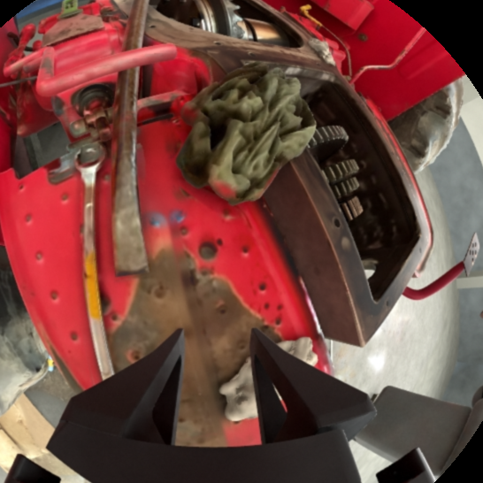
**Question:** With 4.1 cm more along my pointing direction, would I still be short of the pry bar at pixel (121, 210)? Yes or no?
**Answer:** yes

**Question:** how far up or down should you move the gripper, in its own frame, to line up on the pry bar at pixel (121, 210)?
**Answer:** up 6.0 cm

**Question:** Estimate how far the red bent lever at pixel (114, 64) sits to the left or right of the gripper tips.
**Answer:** left 5.8 cm

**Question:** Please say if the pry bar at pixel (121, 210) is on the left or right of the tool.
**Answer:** left

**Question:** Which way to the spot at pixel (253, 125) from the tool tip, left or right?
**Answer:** right

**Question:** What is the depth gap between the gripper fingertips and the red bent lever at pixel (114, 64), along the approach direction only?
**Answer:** approx. 2.2 cm

